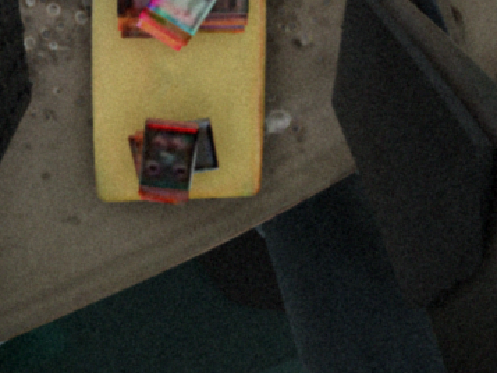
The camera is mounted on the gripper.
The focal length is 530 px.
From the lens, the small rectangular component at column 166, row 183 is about 119 millimetres away.
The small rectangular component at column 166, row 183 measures 12 millimetres across.
